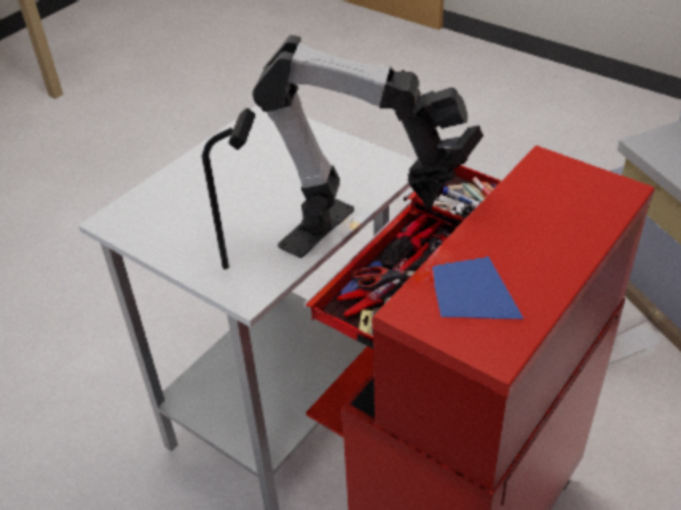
Query: Find the difference in distance from the camera, the surface at (292, 440) versus the large open red drawer at (326, 300). Measure in meters. Leave out the unit.
Result: 0.6
Query: Let me know whether the flat blue sheet at (460, 298) is farther from the camera than 2 metres. (yes/no)
Result: No.
Query: Which one is more in the foreground, the surface at (273, 319) or the surface at (27, 289)?
Result: surface at (273, 319)
Query: Between the surface at (354, 64) and the flat blue sheet at (460, 298), how far is it? Measure in meters. Leave out the unit.
Result: 0.5
Query: The surface at (373, 322) is how far from the camera? Measure in meters. Leave out the unit.
Result: 1.5
Query: Give me the depth of the surface at (354, 64). Measure in meters. Leave out the unit.
Result: 1.6
